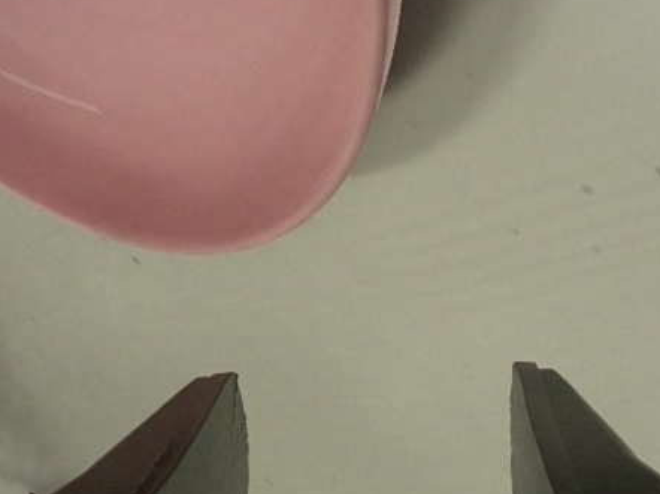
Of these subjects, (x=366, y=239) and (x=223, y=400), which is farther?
(x=366, y=239)

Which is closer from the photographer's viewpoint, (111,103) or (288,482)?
(111,103)

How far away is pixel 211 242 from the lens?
0.257 m

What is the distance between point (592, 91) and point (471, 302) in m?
0.071

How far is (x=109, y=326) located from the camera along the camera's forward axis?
1.289 ft

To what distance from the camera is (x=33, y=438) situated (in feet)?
1.677

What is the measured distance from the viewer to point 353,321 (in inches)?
11.95

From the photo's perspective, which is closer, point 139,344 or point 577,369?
point 577,369

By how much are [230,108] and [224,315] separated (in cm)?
9.2

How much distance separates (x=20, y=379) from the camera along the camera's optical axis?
47.5 centimetres

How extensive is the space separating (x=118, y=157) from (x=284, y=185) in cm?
5.9

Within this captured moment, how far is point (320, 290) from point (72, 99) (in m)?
0.071

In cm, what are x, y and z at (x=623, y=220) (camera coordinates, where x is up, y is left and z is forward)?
(0.5, -5.1, 22.5)

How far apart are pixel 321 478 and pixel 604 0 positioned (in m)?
0.209

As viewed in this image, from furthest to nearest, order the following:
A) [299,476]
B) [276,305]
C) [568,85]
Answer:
1. [299,476]
2. [276,305]
3. [568,85]

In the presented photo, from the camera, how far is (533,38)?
0.210m

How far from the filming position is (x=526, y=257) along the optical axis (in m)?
0.248

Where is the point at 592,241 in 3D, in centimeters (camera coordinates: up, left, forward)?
(0.1, -4.8, 23.3)

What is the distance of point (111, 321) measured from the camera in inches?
15.36

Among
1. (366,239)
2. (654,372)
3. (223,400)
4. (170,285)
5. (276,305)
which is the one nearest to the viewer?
(223,400)

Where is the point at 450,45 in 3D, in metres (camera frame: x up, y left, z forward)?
(0.035, -0.021, 0.223)

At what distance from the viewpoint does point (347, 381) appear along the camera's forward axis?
1.064 ft

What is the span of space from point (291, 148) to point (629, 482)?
0.151 m
